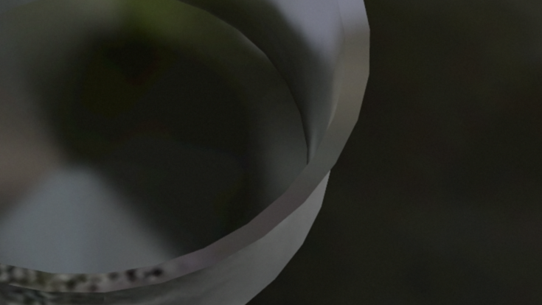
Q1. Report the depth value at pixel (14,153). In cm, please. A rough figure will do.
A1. approximately 68cm

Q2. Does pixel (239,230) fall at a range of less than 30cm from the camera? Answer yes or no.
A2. no

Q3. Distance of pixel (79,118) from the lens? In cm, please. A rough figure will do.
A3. approximately 69cm

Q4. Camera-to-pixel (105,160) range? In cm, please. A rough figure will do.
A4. approximately 68cm

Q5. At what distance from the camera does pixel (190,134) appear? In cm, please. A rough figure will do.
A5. approximately 68cm

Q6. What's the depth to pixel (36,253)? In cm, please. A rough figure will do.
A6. approximately 66cm

